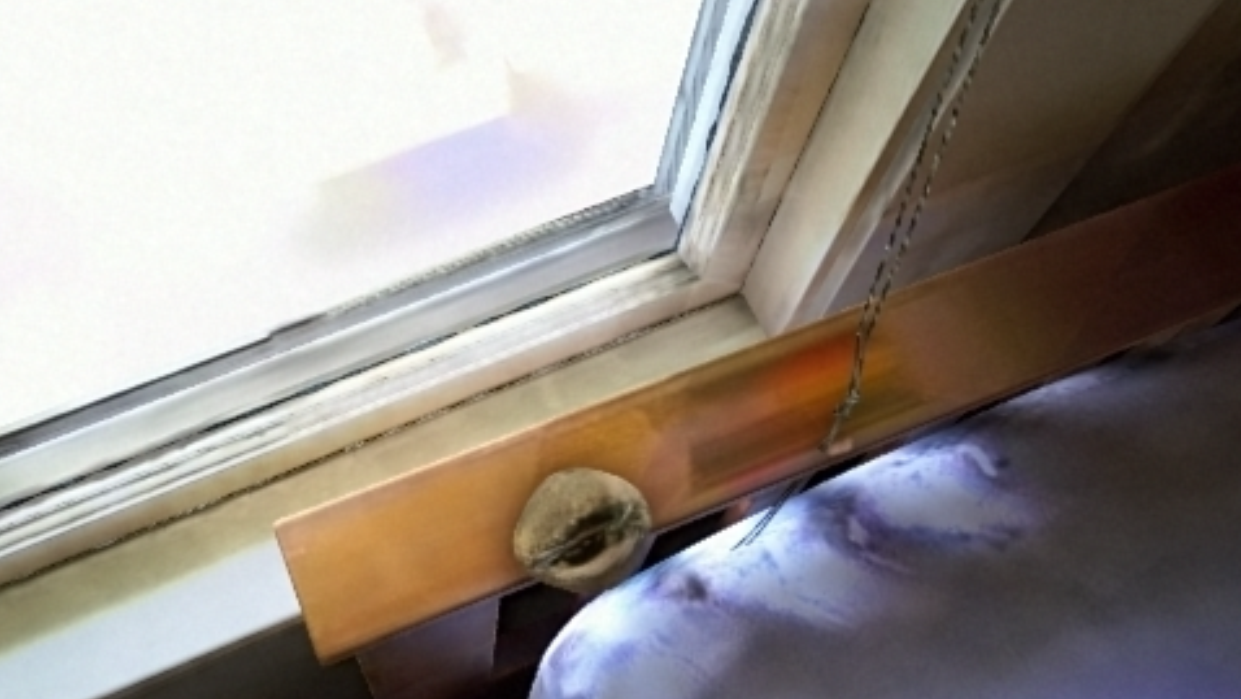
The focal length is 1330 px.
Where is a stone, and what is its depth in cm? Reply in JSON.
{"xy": [572, 521], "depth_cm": 55.6}
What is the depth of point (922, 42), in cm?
57.6
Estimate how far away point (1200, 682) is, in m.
0.688
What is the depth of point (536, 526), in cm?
55.9
